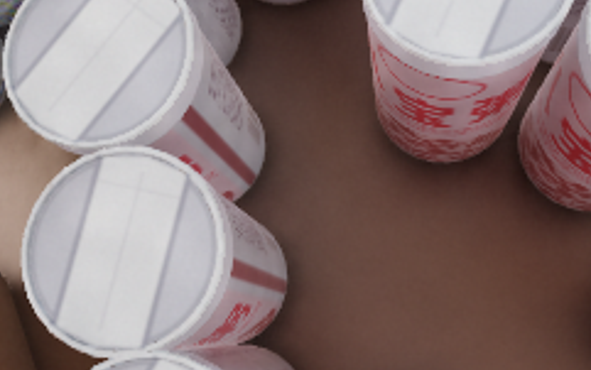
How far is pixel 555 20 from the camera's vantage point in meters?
0.193

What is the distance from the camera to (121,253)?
200 millimetres

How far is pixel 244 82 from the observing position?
336mm

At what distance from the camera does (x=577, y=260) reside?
0.956 feet

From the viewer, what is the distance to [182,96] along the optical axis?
21.0cm

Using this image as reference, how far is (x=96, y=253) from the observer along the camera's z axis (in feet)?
0.660

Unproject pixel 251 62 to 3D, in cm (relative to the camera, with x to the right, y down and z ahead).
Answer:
(-2.2, -6.2, 33.8)

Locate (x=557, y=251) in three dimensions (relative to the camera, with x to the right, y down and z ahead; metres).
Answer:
(0.119, 0.030, 0.294)

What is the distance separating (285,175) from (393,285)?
75mm

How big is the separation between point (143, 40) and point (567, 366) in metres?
0.222

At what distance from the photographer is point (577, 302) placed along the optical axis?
0.288 m

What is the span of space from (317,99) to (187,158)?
102 millimetres

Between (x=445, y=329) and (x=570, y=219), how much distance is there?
76 millimetres

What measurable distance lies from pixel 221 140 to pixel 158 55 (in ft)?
0.179

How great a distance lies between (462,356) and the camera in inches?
11.42

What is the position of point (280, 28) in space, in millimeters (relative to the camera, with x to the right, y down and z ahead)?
(-7, -79, 339)

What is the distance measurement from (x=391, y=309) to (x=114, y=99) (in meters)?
0.160

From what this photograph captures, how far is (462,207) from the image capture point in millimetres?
305
